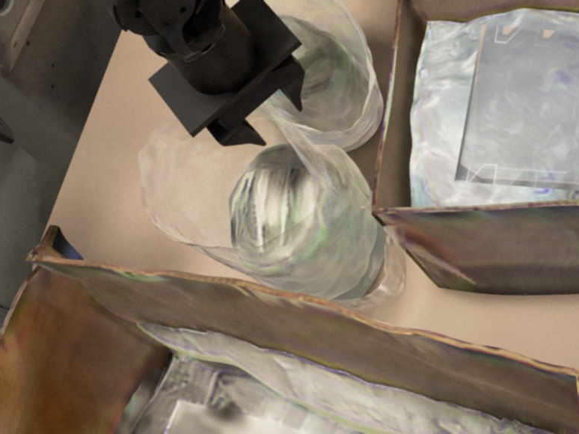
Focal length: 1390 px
Operator: From point (353, 155), how far is the flat translucent rectangle at (514, 87)?
Robot: About 9.2 inches.
Operator: What's the as-the-crow-flies distance from point (80, 412) to point (338, 364)?
Robot: About 9.5 inches.
Operator: Distance of point (56, 149) from the lens?
Robot: About 60.7 inches.
